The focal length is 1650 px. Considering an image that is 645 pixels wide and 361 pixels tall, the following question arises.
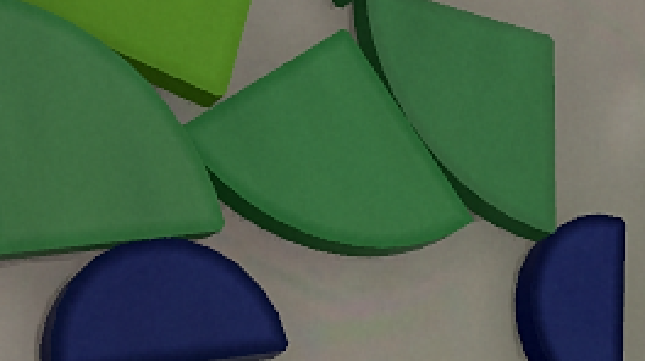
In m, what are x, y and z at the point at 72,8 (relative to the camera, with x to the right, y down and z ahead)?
(-0.025, -0.017, 0.167)

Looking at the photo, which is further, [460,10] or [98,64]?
[460,10]

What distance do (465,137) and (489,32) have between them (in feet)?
0.049

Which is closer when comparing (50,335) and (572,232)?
(50,335)

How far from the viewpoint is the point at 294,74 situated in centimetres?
17.7

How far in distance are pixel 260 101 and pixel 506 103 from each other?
32 millimetres

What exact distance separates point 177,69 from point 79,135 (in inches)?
0.60

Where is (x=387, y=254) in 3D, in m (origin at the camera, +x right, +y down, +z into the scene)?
(0.007, 0.008, 0.178)

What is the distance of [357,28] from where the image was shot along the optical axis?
187mm

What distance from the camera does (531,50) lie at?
7.67 inches

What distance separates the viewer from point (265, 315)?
16.5cm

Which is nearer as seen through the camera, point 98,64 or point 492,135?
point 98,64

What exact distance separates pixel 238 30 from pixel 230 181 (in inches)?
0.69

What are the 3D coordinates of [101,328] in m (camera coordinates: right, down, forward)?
(-0.021, 0.014, 0.157)

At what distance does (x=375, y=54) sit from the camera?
184 millimetres

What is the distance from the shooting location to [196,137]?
0.554 feet

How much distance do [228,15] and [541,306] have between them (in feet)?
0.154

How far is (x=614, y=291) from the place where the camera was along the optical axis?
0.617ft

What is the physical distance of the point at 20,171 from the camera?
155mm

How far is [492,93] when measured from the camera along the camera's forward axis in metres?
0.190
